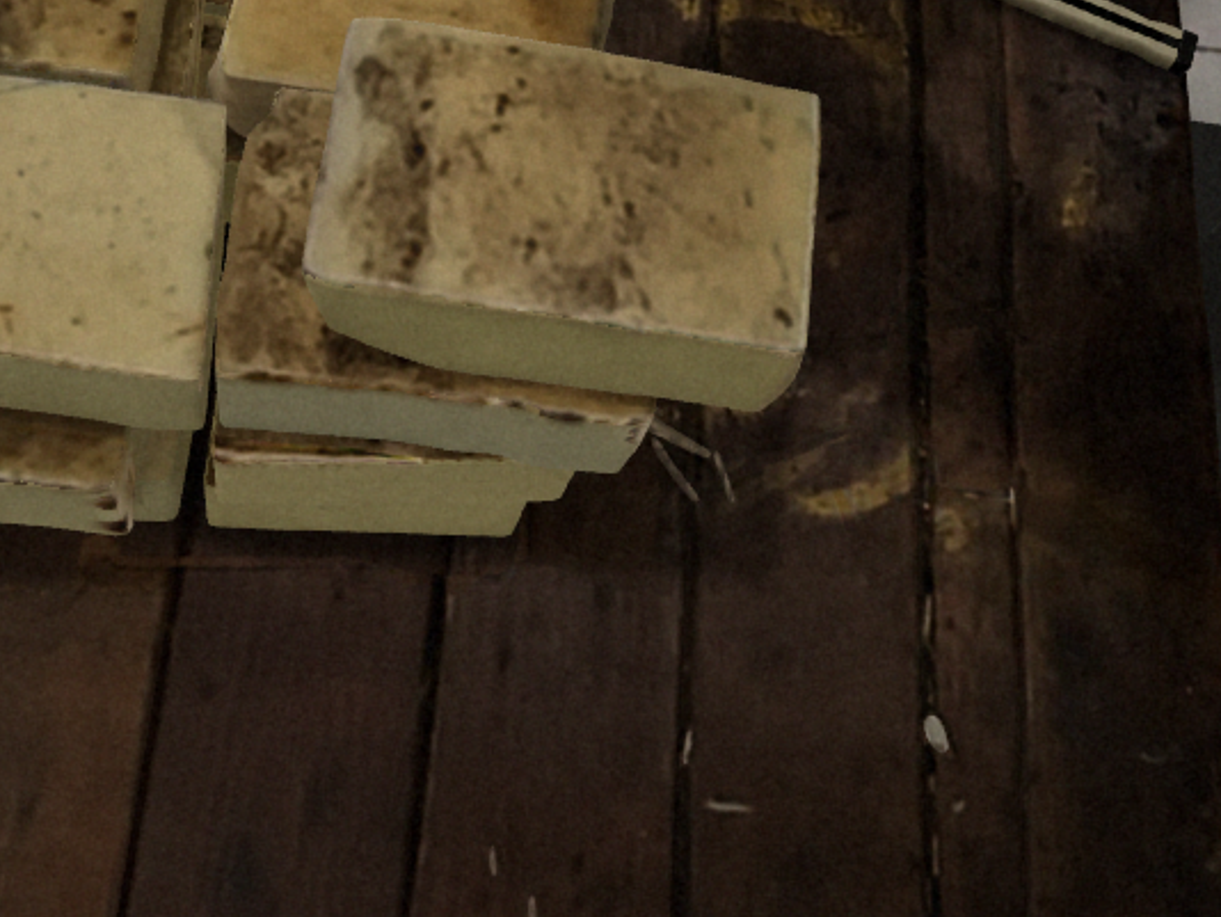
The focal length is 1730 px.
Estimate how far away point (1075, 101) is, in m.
0.788
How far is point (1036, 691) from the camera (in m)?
0.671
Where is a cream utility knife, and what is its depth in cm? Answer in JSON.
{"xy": [1169, 40], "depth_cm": 79.7}
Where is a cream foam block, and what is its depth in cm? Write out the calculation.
Location: (451, 245)
Edge pixels: (317, 177), (811, 256)
Apparent span = √((811 - 317)² + (256 - 177)²) = 500 px
True span ≈ 14.6 cm
Depth = focal length × true span / apparent span = 1730 × 14.6 / 500 = 50.5 cm
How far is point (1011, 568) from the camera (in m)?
0.691
